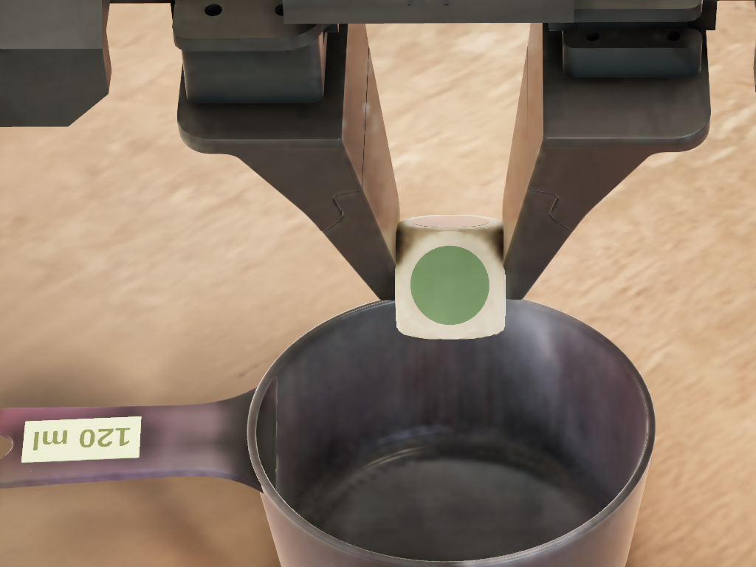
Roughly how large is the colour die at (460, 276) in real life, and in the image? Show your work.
Real size ≈ 2.1 cm
Opposite edges: (395, 276), (504, 276)
Size in the image = 504 - 395 = 109 px
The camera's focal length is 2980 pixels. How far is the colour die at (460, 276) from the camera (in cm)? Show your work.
Depth = focal length × real size / size in the image = 2980 × 2.1 / 109 = 57.4 cm
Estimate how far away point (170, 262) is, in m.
0.71
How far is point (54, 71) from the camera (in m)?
0.50
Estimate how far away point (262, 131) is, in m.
0.52
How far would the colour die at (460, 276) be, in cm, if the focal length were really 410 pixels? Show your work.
Depth = focal length × real size / size in the image = 410 × 2.1 / 109 = 7.9 cm
